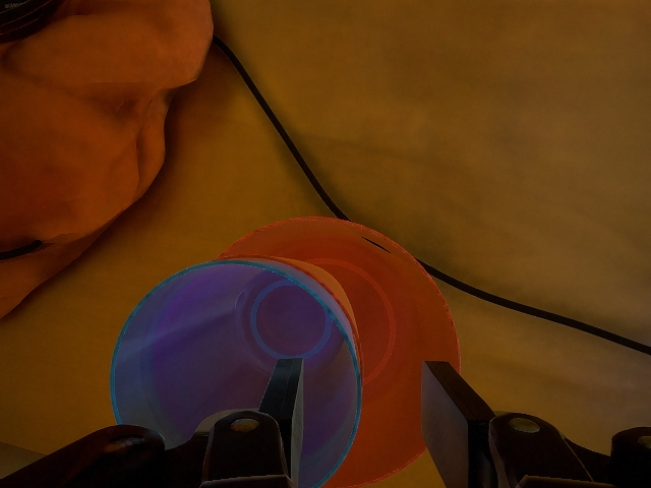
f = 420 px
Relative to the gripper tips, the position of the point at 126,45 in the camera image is higher.
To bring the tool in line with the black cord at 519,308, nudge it right.
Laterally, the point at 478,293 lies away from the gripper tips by 58 millimetres to the right.
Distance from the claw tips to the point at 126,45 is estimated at 169 millimetres.
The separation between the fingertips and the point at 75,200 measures 163 millimetres.
